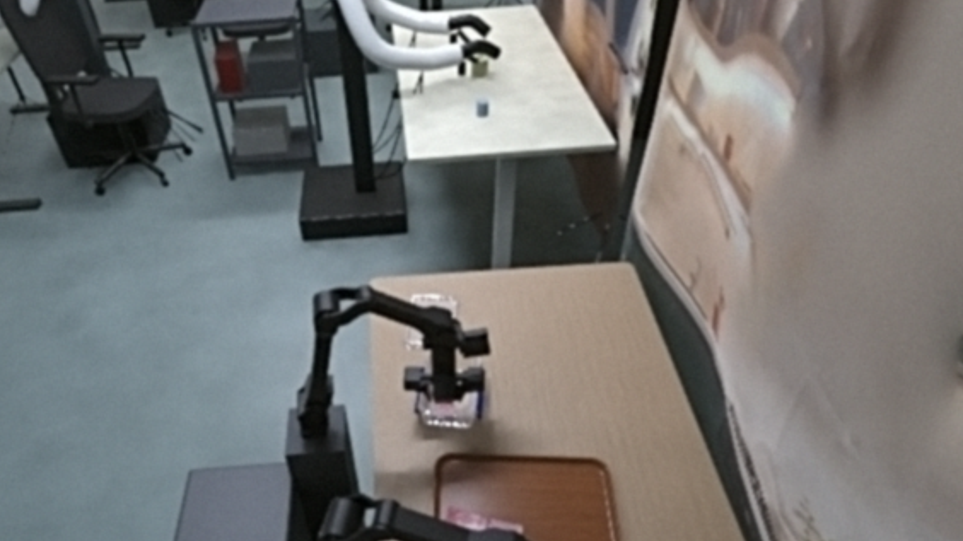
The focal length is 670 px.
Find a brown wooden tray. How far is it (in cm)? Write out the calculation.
Position in the image: (583, 507)
Edge pixels: (432, 509), (617, 516)
Apparent span = sqrt((617 - 432)**2 + (516 - 509)**2) = 185 px
Physical span ~ 38.8 cm
Depth = focal length * physical span / apparent span = 670 * 38.8 / 185 = 140.5 cm
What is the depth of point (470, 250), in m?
3.326
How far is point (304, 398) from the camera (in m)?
1.522
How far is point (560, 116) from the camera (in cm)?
274.2
